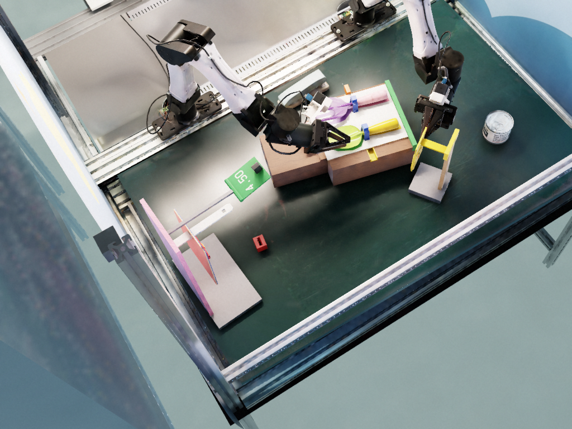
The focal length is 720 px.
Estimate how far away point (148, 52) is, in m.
2.201
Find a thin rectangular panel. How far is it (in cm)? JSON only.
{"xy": [195, 246], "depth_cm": 162.2}
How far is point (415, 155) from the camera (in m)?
1.767
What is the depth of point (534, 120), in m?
1.989
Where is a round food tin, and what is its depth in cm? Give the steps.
Position in the image: (499, 124)
Endpoints: (492, 143), (503, 110)
Size in the image = sqrt((503 - 492)^2 + (143 - 110)^2) = 35 px
Actual size: about 9.3 cm
Depth = focal length * actual size / size in the image = 720 * 9.3 / 35 = 191.3 cm
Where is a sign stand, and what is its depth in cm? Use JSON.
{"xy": [428, 185], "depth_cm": 190.6}
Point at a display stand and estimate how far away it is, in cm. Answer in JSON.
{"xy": [219, 304], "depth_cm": 180.9}
